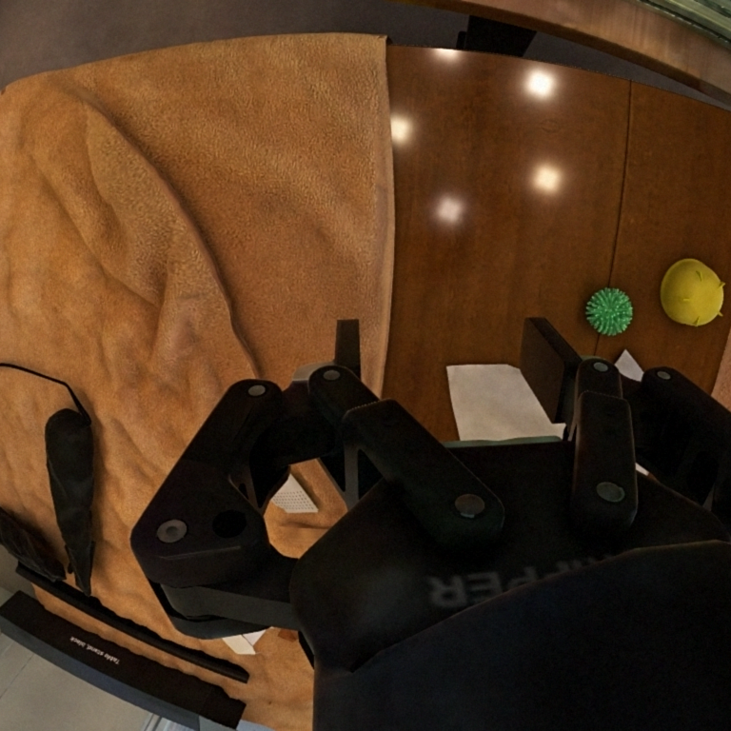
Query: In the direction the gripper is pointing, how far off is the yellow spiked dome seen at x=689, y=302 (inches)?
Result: It's 6.2 in.
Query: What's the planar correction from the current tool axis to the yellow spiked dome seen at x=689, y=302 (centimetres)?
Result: It's 24.8 cm to the right and 3.8 cm down in the gripper's frame.
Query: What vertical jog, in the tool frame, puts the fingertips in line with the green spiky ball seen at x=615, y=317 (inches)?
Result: In the tool frame, the vertical correction needed to align with the green spiky ball seen at x=615, y=317 is 2.3 in down.
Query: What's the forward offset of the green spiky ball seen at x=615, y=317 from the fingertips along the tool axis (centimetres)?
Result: 16.6 cm.
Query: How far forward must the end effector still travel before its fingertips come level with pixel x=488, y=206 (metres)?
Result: That'd be 0.228 m.
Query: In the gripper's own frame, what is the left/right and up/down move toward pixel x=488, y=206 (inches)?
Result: To center pixel x=488, y=206 on the tool axis, the gripper moves 3.2 in to the right and 0.5 in up.
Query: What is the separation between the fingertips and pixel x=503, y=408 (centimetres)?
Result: Looks like 27.3 cm.
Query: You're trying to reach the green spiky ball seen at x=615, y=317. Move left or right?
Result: Pretty sure it's right.
